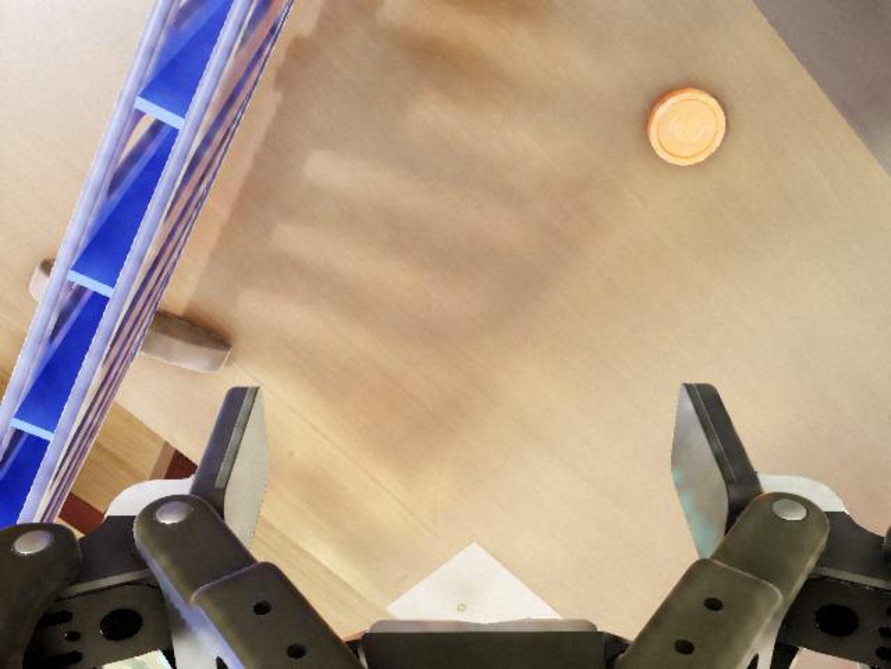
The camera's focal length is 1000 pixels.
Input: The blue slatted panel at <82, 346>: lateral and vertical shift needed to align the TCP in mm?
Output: Left 86 mm and up 1 mm.
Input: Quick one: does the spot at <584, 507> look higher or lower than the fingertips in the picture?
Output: Lower.
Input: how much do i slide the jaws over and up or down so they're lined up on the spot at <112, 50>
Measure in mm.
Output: Left 140 mm and up 22 mm.
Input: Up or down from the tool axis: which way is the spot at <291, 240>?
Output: Down.
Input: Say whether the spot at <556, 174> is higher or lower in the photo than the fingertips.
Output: Higher.
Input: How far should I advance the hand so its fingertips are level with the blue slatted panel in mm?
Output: 21 mm.
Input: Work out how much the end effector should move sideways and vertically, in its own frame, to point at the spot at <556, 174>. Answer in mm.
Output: Right 42 mm and down 30 mm.
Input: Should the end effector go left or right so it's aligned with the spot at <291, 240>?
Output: Left.
